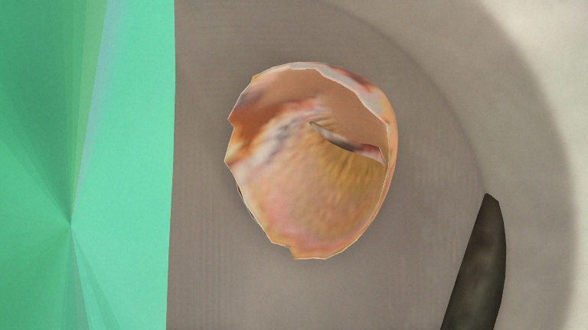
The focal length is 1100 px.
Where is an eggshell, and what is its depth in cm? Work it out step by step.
Position in the image: (275, 155)
Edges: (302, 259), (318, 61)
Apparent span = √((318 − 302)² + (259 − 61)²) = 199 px
Physical span ≈ 4.7 cm
Distance = focal length × physical span / apparent span = 1100 × 4.7 / 199 = 26.0 cm
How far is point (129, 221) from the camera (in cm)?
16.7
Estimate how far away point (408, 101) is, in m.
0.28
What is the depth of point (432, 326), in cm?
28.6
